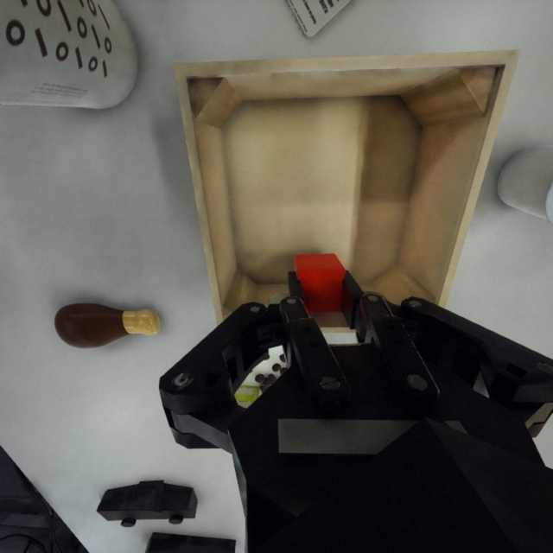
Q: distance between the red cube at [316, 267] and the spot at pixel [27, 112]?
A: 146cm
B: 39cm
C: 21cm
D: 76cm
C
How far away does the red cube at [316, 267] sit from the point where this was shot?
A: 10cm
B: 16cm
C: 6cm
B
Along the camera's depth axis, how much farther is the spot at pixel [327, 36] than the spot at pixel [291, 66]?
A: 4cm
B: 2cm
A
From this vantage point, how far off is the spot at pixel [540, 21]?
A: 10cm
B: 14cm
B
